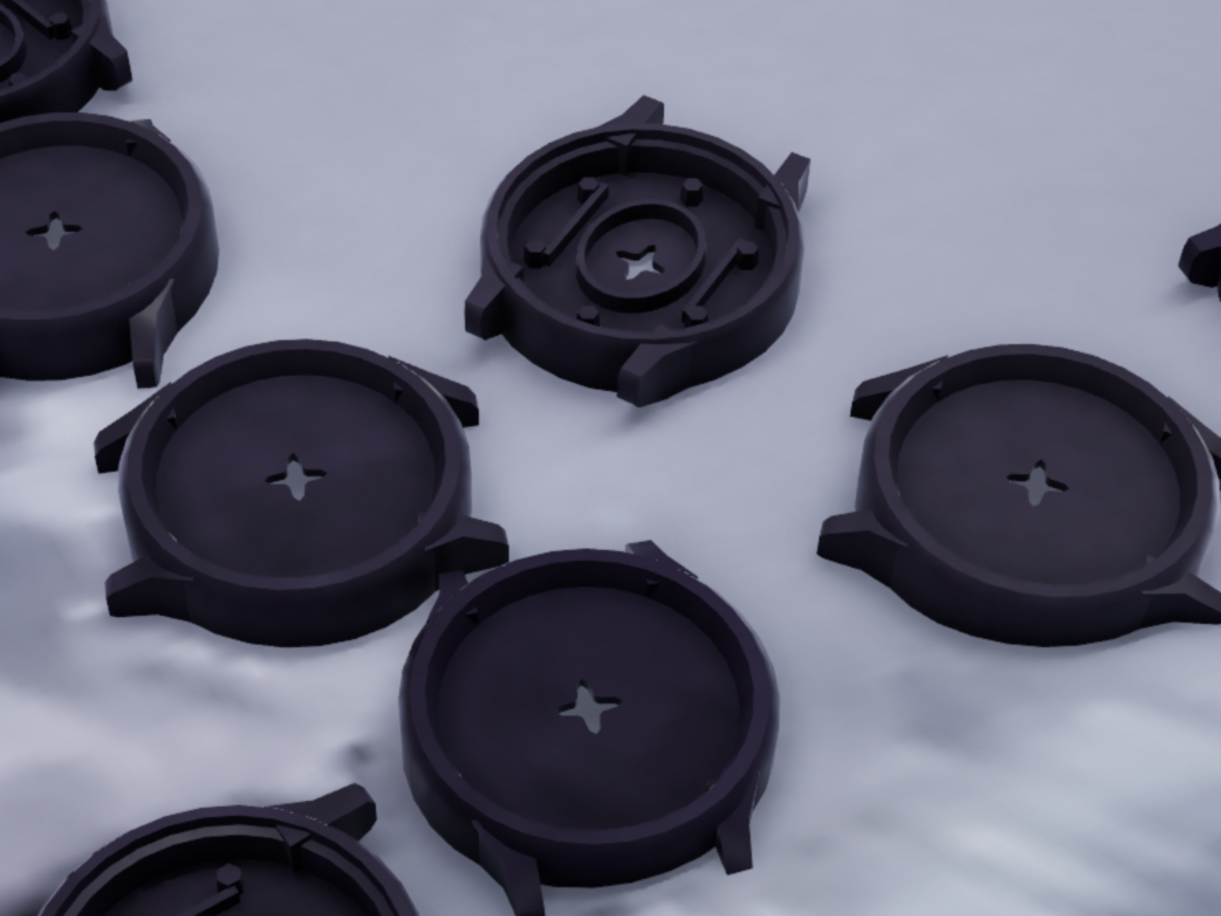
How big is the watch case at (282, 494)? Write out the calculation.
Real span ≈ 4.8 cm
Edges: (121, 507), (471, 479)
Span in the image = √((471 − 121)² + (507 − 479)²) = 351 px
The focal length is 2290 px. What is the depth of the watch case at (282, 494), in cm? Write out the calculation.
Depth = focal length × real span ÷ span in the image = 2290 × 4.8 ÷ 351 = 31.3 cm
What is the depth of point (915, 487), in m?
0.32
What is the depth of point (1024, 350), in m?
0.33
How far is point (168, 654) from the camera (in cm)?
30.7
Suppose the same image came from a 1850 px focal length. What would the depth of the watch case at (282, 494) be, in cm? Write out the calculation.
Depth = focal length × real span ÷ span in the image = 1850 × 4.8 ÷ 351 = 25.3 cm
